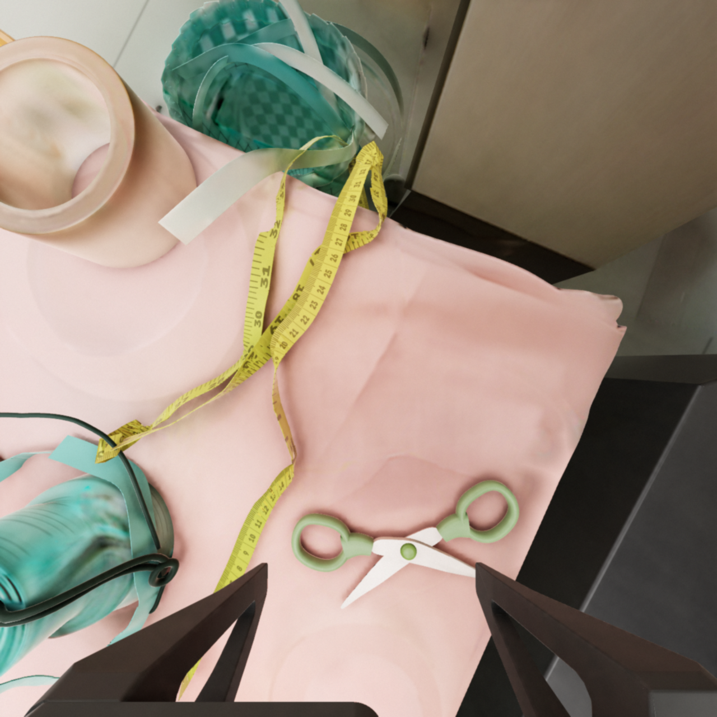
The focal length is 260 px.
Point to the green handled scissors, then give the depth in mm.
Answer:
[394,557], 163 mm

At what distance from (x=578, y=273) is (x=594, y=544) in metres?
0.350

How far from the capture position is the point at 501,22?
0.220 m

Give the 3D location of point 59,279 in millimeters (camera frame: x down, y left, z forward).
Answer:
(-55, 207, 179)

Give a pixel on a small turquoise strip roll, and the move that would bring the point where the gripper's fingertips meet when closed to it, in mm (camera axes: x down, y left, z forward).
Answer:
(122, 539), offset (1, 143, 27)

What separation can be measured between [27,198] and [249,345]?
0.150 m

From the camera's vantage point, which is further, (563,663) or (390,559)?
(563,663)

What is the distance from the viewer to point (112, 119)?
129 millimetres

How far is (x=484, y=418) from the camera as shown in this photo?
168mm

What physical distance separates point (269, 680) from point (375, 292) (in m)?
0.265

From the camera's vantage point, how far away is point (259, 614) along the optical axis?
0.113 metres

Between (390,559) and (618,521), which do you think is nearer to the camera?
(390,559)

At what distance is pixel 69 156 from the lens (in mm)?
172

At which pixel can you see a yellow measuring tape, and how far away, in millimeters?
(333, 247), 155 millimeters

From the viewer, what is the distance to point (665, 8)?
18.5 cm

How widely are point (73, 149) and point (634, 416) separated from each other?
49.3 centimetres

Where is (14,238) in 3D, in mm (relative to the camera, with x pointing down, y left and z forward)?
(-83, 239, 181)

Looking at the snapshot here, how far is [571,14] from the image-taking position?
0.203 meters

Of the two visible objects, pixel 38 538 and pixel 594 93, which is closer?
pixel 38 538

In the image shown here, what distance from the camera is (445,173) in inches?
13.36
